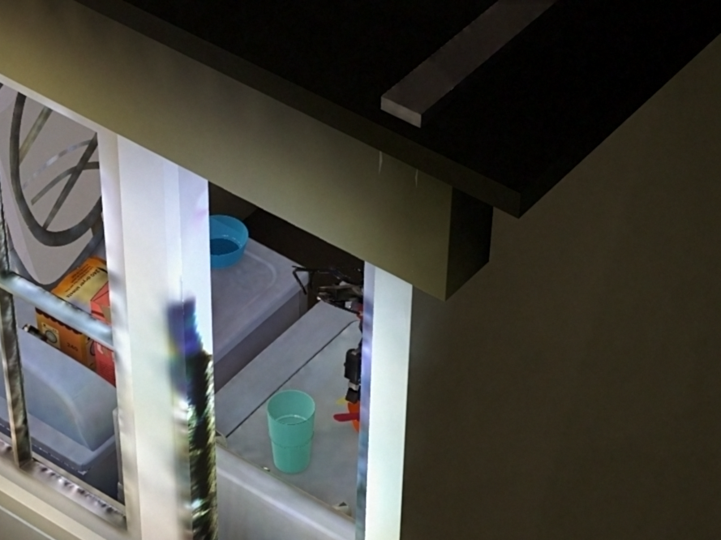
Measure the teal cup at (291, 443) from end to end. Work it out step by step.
Actual size ≈ 15.4 cm
Endpoints: (291, 390), (291, 473)
Apparent size = 473 - 390 = 83 px
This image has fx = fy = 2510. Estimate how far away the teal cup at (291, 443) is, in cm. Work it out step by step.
Distance from the camera = focal length * actual size / apparent size = 2510 * 15.4 / 83 = 465.7 cm
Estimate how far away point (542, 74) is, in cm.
312.5
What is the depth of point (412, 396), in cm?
339.5
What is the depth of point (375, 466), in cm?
351.6
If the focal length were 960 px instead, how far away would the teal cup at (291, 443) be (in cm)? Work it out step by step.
Distance from the camera = focal length * actual size / apparent size = 960 * 15.4 / 83 = 178.1 cm
